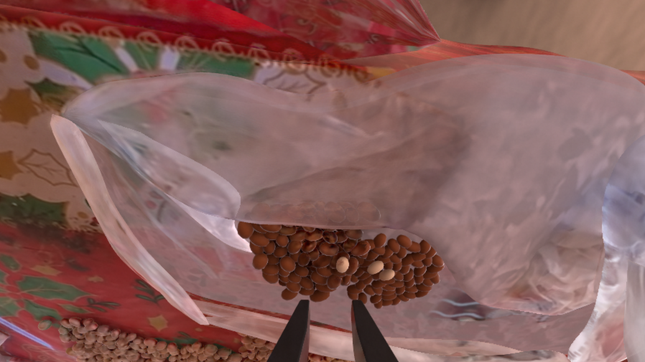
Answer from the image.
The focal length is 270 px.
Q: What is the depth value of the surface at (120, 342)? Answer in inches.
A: 7.5
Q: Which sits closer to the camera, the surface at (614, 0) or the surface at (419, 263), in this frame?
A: surface at (419, 263)
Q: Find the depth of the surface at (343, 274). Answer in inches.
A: 5.5
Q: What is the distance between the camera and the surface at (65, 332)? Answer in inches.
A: 7.4
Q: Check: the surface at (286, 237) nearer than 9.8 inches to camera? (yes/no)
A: yes
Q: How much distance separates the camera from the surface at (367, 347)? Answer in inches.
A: 3.5
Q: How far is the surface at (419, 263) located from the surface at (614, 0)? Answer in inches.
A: 41.0
